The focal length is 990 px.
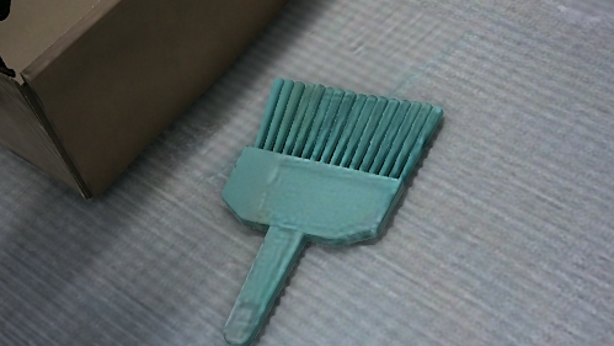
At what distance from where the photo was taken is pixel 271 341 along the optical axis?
572 millimetres

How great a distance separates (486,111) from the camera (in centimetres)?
64.1

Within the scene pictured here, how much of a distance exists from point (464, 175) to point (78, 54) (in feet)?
0.80

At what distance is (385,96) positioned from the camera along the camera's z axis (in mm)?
663

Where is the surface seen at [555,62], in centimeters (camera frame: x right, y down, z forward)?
(16.5, -7.3, 65.4)

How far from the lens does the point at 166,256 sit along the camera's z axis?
0.62 meters

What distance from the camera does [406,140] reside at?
0.63m

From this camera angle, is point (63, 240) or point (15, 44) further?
point (15, 44)

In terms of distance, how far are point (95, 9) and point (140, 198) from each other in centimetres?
13.2

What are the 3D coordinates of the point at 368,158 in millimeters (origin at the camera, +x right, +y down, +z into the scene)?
(39, -9, 625)

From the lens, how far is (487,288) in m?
0.57

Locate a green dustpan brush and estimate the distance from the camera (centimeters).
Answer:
(357,212), 60.1 centimeters

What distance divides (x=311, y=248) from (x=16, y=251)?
0.636ft

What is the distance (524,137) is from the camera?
623 mm

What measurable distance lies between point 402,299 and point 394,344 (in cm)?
2.8

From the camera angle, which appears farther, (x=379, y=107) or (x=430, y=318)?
(x=379, y=107)

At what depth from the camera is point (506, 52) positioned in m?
0.67
